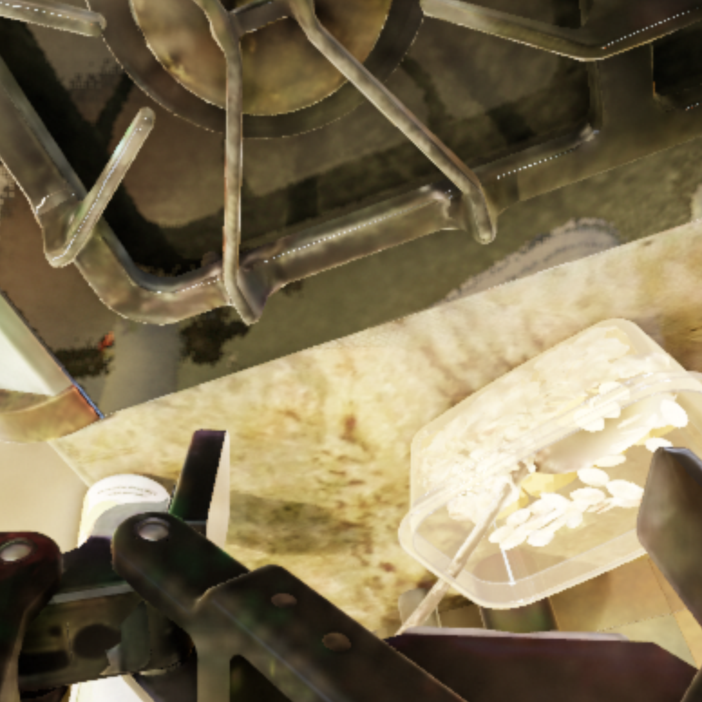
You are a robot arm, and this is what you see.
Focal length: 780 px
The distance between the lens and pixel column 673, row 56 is 13.2 in.
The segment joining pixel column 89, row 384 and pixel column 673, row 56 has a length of 12.1 in.
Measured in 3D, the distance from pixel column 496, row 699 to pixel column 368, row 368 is 13.4 in.
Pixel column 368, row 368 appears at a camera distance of 16.7 in.
